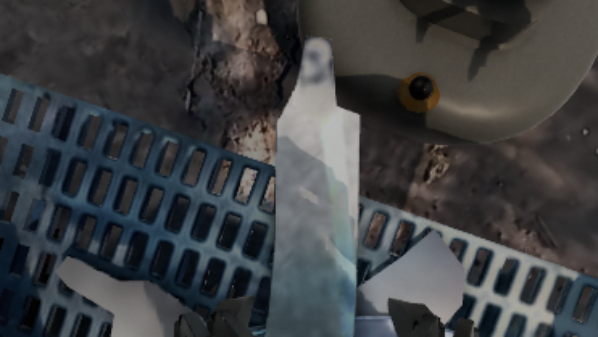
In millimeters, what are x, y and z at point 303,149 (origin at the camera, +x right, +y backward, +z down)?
(4, -261, -12)

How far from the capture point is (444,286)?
24.8cm

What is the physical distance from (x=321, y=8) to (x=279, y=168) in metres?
0.484

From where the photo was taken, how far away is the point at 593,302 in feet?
0.812

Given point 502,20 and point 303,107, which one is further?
point 502,20

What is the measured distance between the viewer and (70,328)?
0.858 ft

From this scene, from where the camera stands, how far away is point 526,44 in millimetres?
638

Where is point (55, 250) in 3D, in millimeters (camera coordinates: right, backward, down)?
(-177, -266, 62)

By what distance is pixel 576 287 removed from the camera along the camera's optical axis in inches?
9.79

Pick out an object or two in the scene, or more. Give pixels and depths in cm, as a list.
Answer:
- bent metal blade [324, 291]: 24.4 cm

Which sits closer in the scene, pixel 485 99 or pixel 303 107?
pixel 303 107

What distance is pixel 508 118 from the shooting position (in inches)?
25.55

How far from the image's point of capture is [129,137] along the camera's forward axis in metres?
0.270

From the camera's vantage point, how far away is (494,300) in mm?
250

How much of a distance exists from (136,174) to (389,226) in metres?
0.185

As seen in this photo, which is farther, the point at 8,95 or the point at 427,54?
the point at 427,54

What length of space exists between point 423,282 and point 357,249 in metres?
0.053

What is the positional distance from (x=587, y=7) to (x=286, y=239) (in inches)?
27.76
